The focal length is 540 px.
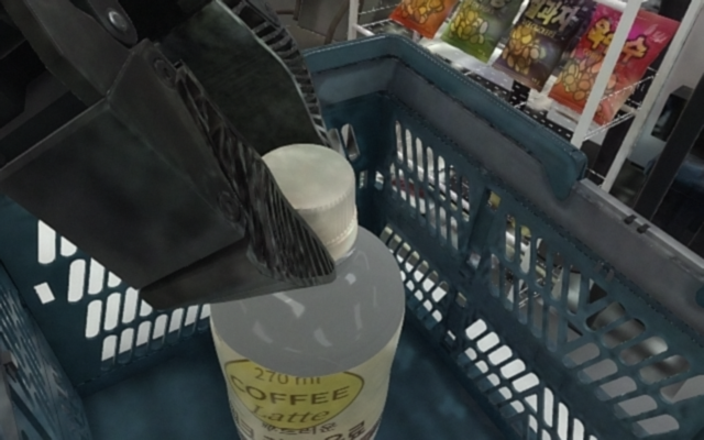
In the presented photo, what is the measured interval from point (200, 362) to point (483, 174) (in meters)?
0.287

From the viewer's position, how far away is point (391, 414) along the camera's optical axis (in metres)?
0.438

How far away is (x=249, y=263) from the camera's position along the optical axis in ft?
0.323

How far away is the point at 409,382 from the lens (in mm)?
460

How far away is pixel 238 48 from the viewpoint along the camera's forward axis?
0.468ft

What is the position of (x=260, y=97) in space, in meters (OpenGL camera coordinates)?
(-0.026, 0.035, -0.156)

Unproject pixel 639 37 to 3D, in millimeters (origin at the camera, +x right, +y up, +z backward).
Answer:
(560, 354, -1052)

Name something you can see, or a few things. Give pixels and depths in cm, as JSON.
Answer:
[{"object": "dark purple snack bag", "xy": [526, 51], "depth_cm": 119.7}, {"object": "dark teal basket", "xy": [455, 386], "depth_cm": 45.9}, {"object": "green snack bag", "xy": [485, 28], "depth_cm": 126.7}]

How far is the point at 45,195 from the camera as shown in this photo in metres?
0.089

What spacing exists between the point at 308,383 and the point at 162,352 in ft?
1.094

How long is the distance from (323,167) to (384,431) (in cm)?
33.5

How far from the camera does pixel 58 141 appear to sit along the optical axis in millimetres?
82

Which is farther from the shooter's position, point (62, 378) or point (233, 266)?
point (62, 378)

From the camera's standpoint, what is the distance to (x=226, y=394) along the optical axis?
1.453ft

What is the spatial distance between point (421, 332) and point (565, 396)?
0.161 metres

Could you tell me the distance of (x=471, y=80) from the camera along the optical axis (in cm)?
34.3

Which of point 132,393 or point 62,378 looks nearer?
point 62,378

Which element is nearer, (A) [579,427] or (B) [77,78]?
(B) [77,78]
